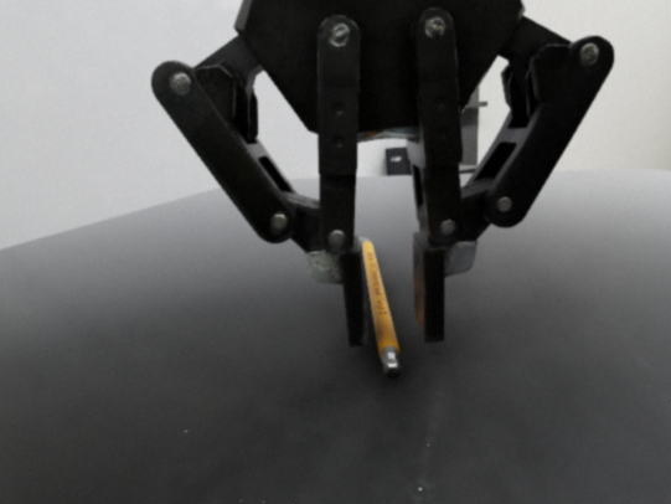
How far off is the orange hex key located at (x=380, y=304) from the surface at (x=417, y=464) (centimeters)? The distance is about 7.6 cm.
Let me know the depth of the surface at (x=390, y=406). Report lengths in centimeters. Estimated at 11.7 cm.
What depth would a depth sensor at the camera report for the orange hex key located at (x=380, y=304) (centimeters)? It's about 16.5 cm away.
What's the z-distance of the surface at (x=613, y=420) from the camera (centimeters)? 10.3 cm from the camera.
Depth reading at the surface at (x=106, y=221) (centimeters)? Roughly 43.1 cm from the viewpoint.
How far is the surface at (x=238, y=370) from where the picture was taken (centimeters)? It's 14.2 cm away.
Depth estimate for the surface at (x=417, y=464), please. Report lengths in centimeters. 9.6 cm, roughly.
